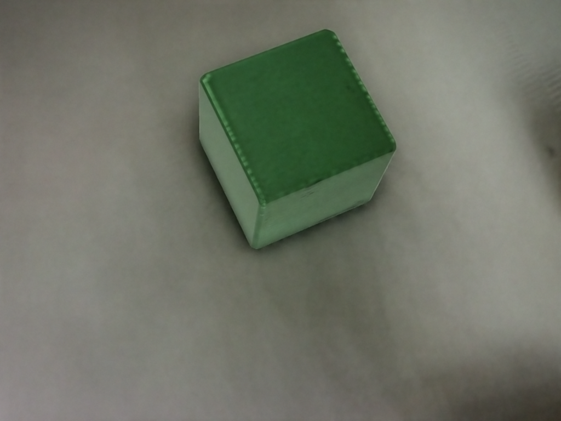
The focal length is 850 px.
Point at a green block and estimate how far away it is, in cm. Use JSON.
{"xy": [281, 134], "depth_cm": 25.8}
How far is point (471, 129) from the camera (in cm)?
31.8
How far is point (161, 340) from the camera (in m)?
0.28
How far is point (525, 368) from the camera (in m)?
0.29
